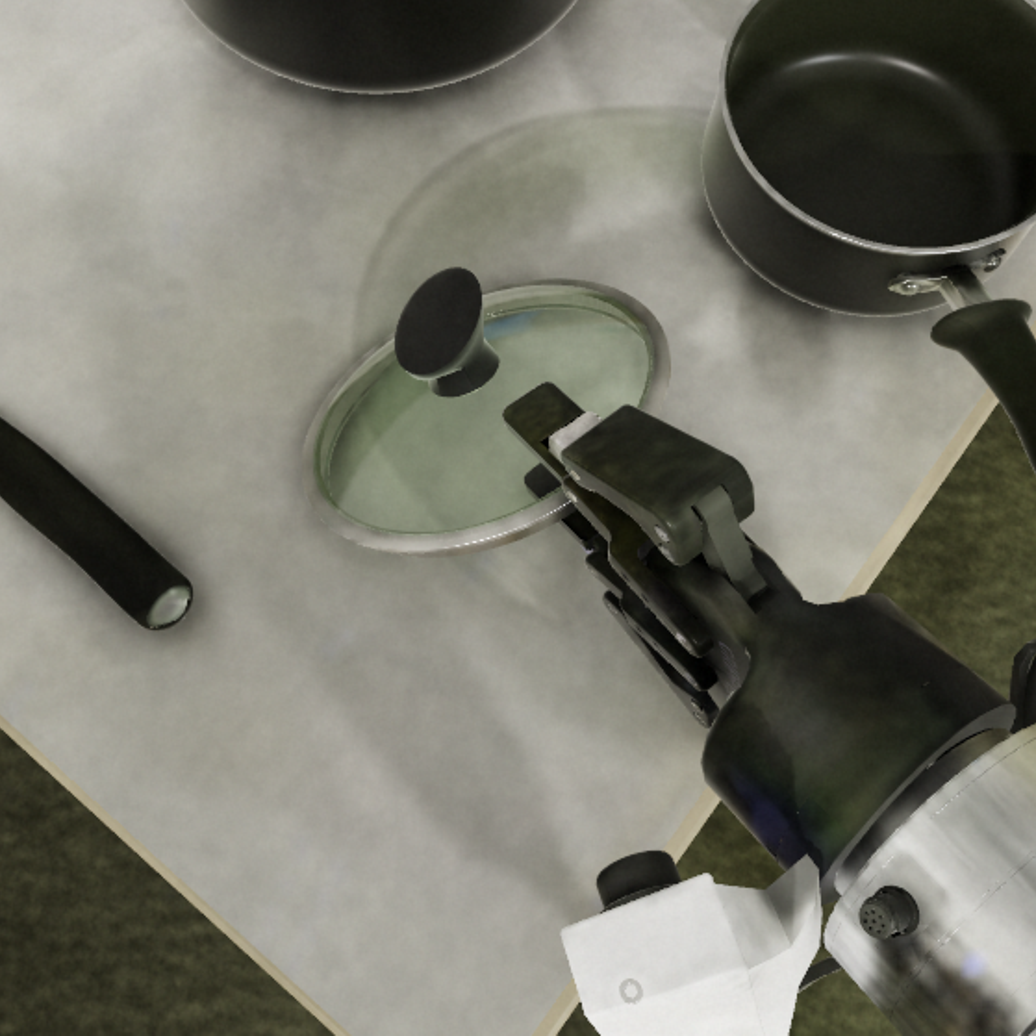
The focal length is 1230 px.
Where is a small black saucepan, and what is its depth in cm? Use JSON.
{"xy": [873, 113], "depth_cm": 56.9}
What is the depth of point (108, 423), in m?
0.53
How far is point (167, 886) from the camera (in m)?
0.89
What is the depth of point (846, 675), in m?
0.32
